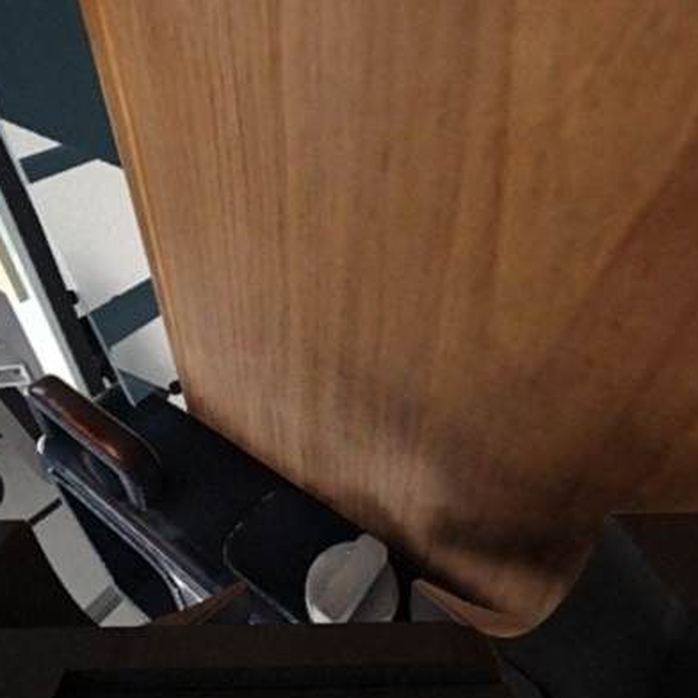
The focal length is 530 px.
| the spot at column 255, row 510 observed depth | 18.6 cm. |
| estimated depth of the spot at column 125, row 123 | 13.7 cm. |
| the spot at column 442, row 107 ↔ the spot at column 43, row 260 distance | 23.5 cm. |
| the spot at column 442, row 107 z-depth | 8.4 cm. |
